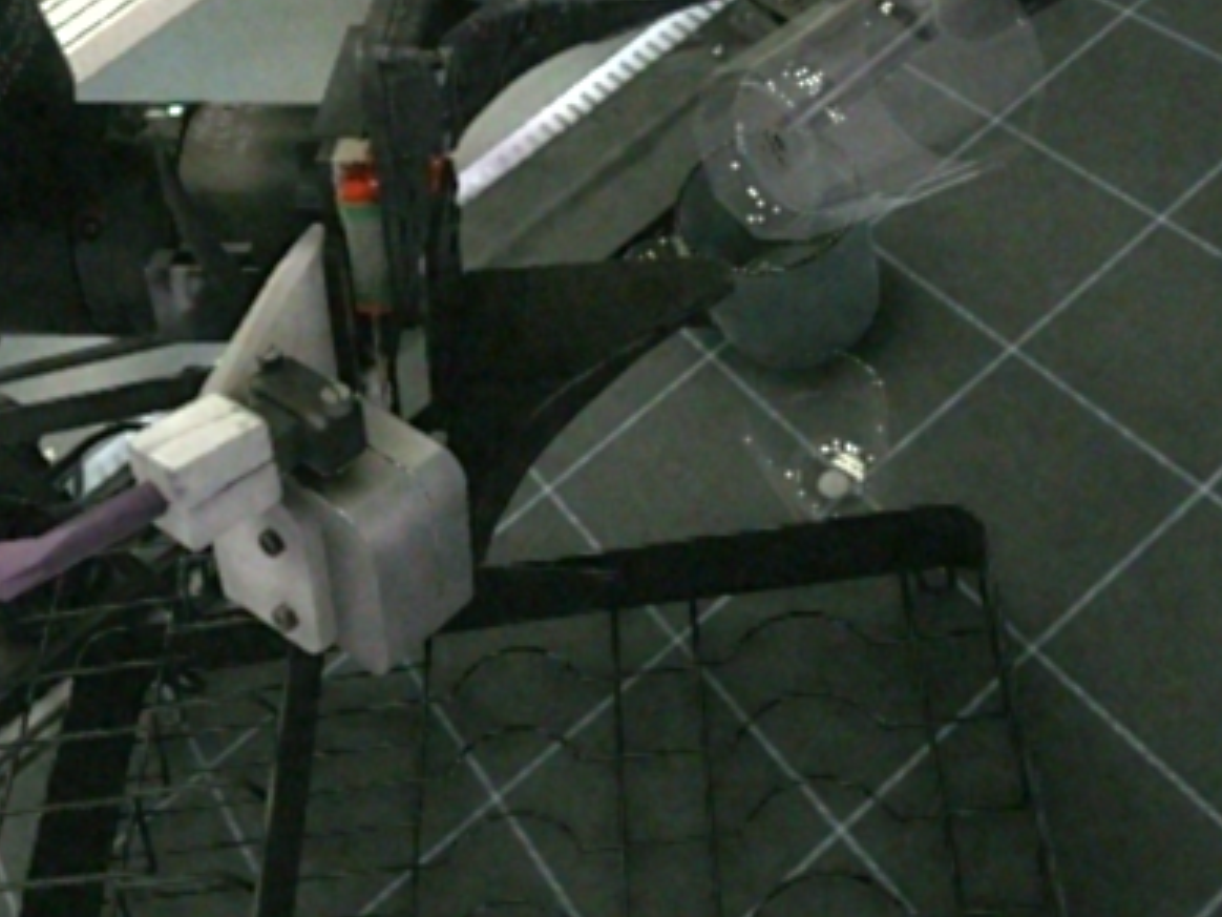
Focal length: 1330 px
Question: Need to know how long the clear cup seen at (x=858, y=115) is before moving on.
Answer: Around 9cm.

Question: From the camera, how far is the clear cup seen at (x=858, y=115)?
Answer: Around 32cm.

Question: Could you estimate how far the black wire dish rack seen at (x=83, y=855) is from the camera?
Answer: Around 58cm.

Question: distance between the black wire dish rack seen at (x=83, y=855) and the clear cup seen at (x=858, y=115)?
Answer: Around 49cm.

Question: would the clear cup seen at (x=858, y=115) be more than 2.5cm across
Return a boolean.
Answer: True

